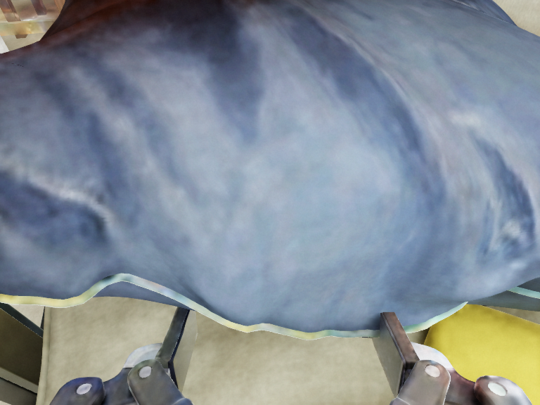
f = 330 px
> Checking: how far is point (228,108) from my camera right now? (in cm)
11.0cm.
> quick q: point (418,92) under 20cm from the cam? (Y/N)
Y.
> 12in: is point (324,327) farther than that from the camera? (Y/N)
N.
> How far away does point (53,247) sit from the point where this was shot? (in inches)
3.9in.
